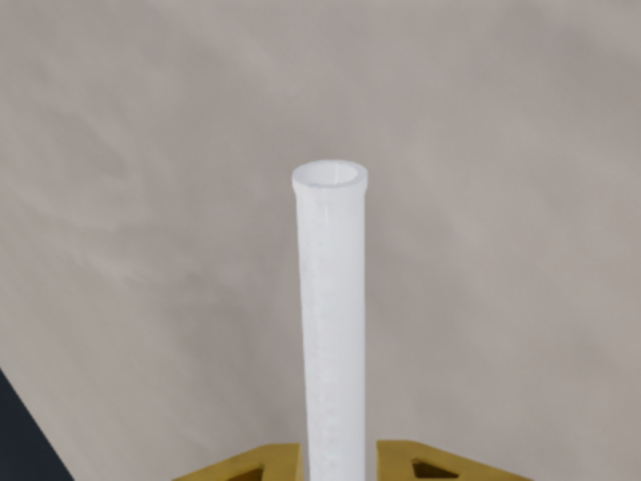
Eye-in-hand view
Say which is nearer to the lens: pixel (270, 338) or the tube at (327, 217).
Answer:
tube at (327, 217)
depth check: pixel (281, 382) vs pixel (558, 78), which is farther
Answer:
pixel (281, 382)
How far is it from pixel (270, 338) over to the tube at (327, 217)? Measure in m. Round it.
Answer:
0.14
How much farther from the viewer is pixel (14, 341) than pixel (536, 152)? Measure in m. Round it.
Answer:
0.15
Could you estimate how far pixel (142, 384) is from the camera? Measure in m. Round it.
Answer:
0.25
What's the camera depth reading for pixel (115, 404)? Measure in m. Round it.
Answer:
0.26
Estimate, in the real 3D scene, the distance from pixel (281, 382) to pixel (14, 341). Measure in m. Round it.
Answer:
0.15
